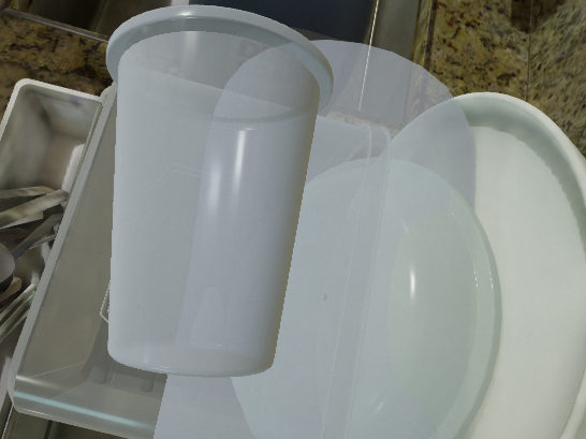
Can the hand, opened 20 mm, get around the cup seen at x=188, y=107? No
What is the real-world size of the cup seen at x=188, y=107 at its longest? The longest side of the cup seen at x=188, y=107 is approximately 95 mm.
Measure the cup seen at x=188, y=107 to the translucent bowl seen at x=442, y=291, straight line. distance from the cup seen at x=188, y=107 to the translucent bowl seen at x=442, y=291 is roughly 121 mm
